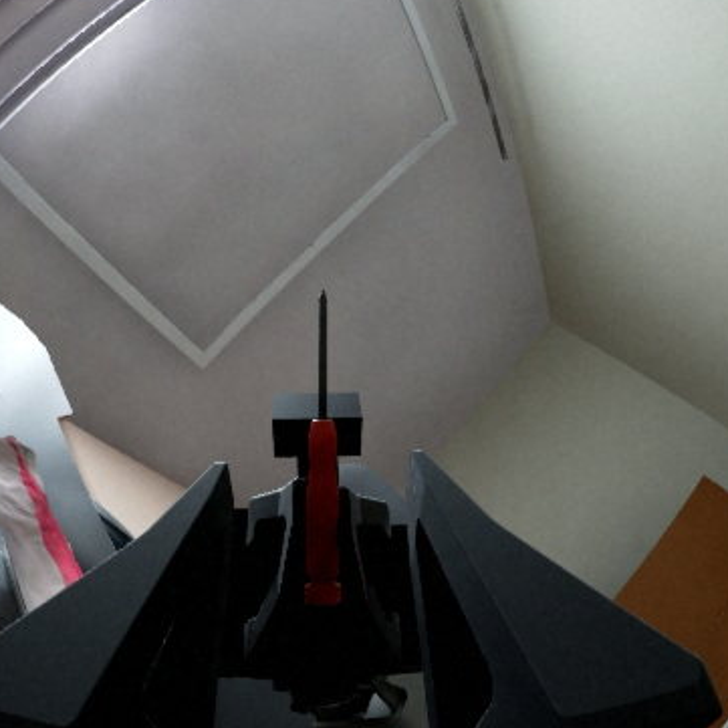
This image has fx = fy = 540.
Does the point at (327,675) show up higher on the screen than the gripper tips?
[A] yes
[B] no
B
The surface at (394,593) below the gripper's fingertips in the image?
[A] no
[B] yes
B
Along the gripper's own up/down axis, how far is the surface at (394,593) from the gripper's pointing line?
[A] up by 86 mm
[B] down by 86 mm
B
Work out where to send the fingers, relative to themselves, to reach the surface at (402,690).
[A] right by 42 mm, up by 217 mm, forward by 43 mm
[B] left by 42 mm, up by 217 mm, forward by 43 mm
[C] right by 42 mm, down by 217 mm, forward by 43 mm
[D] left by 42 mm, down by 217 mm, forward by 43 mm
C
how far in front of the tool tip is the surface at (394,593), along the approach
26 mm
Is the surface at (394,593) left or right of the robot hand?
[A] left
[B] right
B
